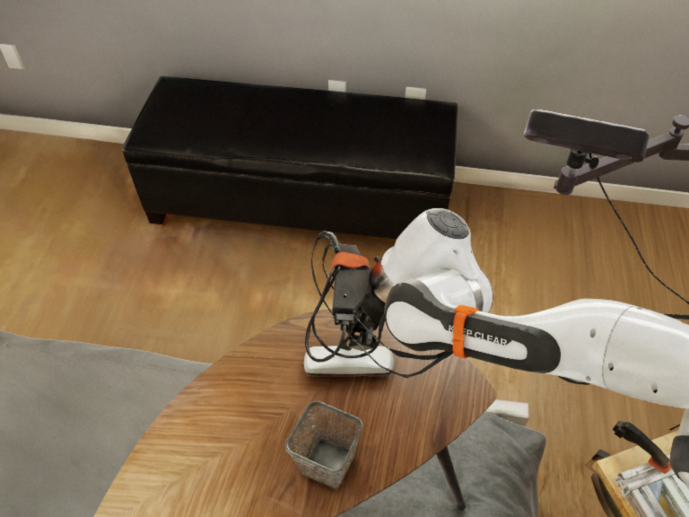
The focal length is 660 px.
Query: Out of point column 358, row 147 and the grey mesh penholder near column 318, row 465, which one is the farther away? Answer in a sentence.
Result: Point column 358, row 147 is the farther one.
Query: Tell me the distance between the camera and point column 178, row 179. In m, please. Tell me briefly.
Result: Roughly 2.49 m.
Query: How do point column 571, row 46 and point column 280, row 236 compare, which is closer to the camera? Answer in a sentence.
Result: That's point column 571, row 46.
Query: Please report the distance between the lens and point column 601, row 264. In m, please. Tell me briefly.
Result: About 2.65 m.
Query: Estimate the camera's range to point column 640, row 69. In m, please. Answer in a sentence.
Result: I'd estimate 2.39 m.
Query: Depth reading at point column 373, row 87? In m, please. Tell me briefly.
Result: About 2.61 m.
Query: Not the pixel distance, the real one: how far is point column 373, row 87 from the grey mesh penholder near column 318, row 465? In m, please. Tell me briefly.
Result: 1.90 m
